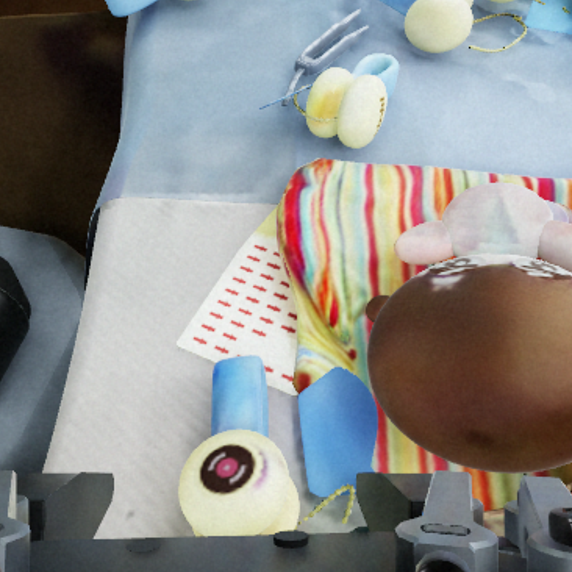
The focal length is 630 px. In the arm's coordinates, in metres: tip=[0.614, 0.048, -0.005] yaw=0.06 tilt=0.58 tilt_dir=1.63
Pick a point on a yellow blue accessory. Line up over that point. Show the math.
Yellow blue accessory: at (250, 468)
Where the gripper would land: (237, 536)
Error right in the picture ~ 0.004 m
Error up in the picture ~ 0.022 m
Picture right, in the arm's axes = (cos(yaw), sin(yaw)) = (cos(0.06), sin(0.06)) = (0.998, 0.060)
Picture up, in the arm's axes = (-sin(yaw), cos(yaw)) = (-0.060, 0.998)
Move = error right * picture right + error up * picture up = 0.004 * (0.998, 0.060) + 0.022 * (-0.060, 0.998) = (0.003, 0.022) m
New position = tip + move = (0.614, 0.048) + (0.003, 0.022) = (0.617, 0.070) m
Distance to move = sqrt(0.003**2 + 0.022**2) = 0.022 m
Lined up before the move (within 0.02 m)? 0.022 >= 0.02, so no
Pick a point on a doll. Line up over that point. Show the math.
Doll: at (561, 383)
Where the gripper would land: (237, 536)
Error right in the picture ~ 0.111 m
Error up in the picture ~ 0.040 m
Picture right, in the arm's axes = (cos(yaw), sin(yaw)) = (cos(0.06), sin(0.06)) = (0.998, 0.060)
Picture up, in the arm's axes = (-sin(yaw), cos(yaw)) = (-0.060, 0.998)
Move = error right * picture right + error up * picture up = 0.111 * (0.998, 0.060) + 0.040 * (-0.060, 0.998) = (0.108, 0.047) m
New position = tip + move = (0.614, 0.048) + (0.108, 0.047) = (0.722, 0.095) m
Distance to move = sqrt(0.108**2 + 0.047**2) = 0.118 m
Lined up before the move (within 0.02 m)? 0.118 >= 0.02, so no
